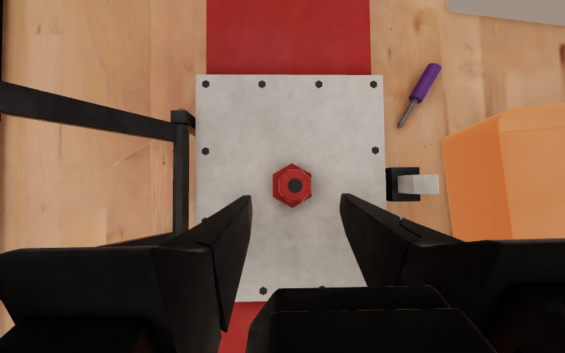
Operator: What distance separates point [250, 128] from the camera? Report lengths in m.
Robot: 0.144 metres from the camera.
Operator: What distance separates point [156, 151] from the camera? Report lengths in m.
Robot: 0.225 metres from the camera.
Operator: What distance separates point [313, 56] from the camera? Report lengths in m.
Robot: 0.156 metres from the camera.
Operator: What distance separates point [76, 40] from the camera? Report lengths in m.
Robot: 0.228 metres from the camera.
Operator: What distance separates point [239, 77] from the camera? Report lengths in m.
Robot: 0.145 metres from the camera.
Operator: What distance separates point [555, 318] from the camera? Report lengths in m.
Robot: 0.032 metres from the camera.
